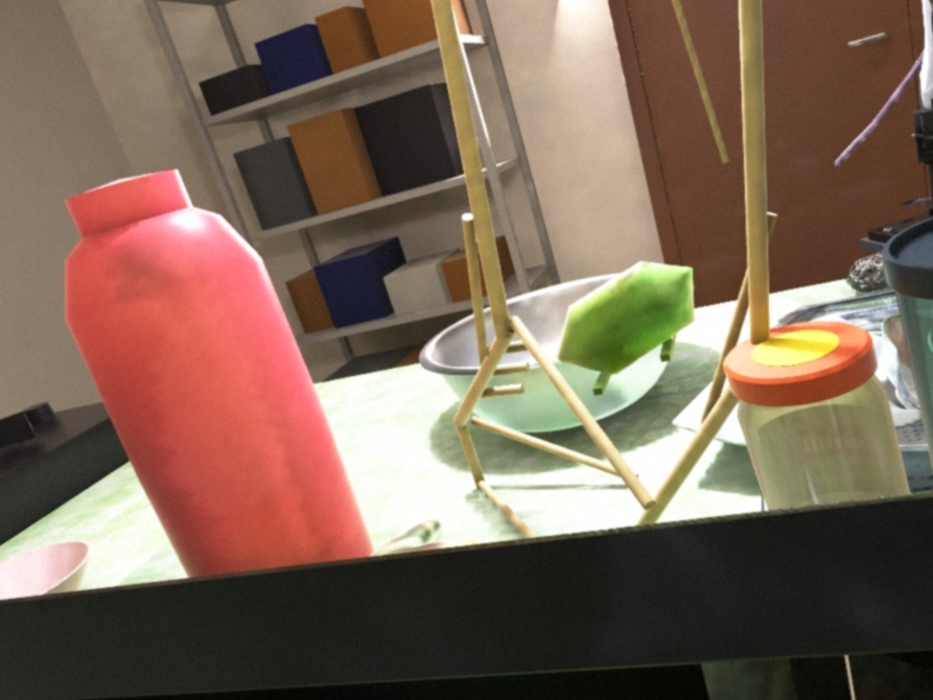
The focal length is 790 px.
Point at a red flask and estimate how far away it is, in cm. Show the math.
Pixel: (150, 282)
Edge pixels: (111, 421), (297, 345)
Apparent size = sqrt((297 - 111)^2 + (421 - 345)^2) = 201 px
Actual size ≈ 11.7 cm
Depth = focal length * actual size / apparent size = 790 * 11.7 / 201 = 46.0 cm
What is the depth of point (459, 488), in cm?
63.3
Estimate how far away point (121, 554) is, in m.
0.698
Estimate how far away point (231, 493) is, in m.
0.472
